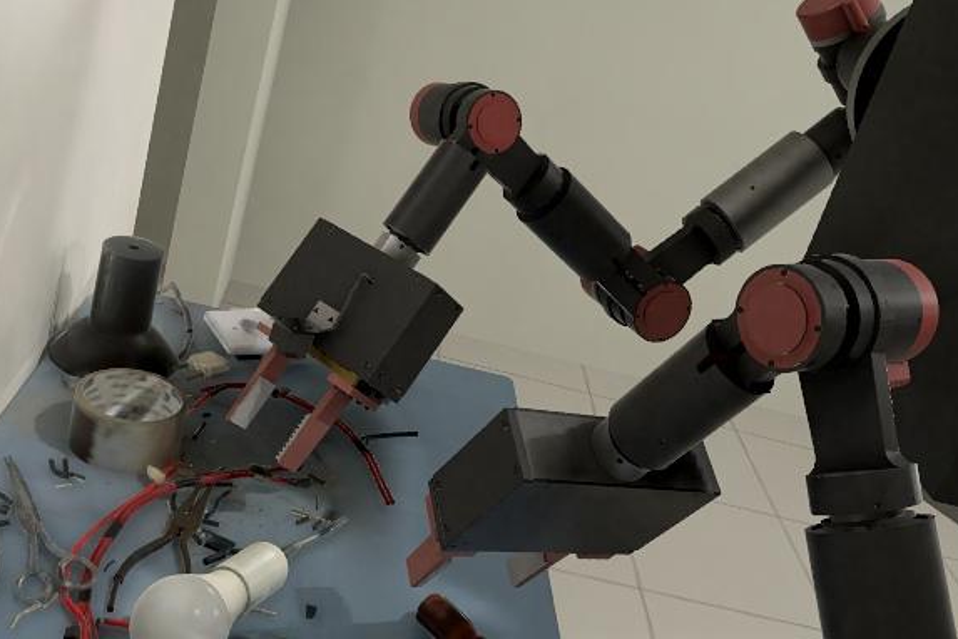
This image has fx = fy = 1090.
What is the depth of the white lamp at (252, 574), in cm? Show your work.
Actual size ≈ 3.5 cm
Edge pixels: (238, 552), (266, 596)
Size in pixels = sqrt((266 - 238)^2 + (596 - 552)^2) = 52 px
Distance = focal length * actual size / size in pixels = 1090 * 3.5 / 52 = 73.4 cm
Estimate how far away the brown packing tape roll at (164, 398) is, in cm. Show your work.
Actual size ≈ 8.4 cm
Edge pixels: (71, 412), (183, 430)
Size in pixels = sqrt((183 - 71)^2 + (430 - 412)^2) = 113 px
Distance = focal length * actual size / size in pixels = 1090 * 8.4 / 113 = 81.0 cm
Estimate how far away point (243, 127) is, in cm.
258.1
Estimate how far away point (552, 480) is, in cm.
56.2
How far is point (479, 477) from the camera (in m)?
0.587
